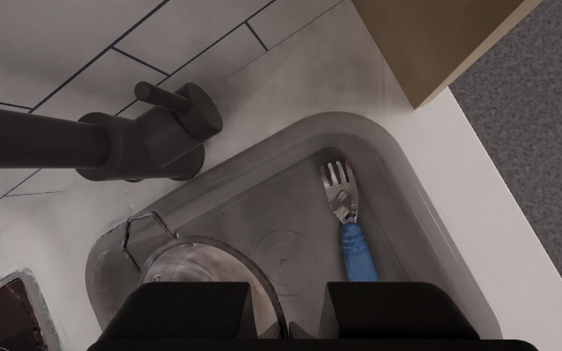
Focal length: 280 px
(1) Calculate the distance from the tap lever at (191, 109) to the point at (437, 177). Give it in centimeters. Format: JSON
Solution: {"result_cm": 13.1}
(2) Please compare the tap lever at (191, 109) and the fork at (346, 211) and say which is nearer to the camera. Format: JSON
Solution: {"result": "tap lever"}
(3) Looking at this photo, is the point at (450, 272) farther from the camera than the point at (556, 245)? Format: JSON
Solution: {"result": false}
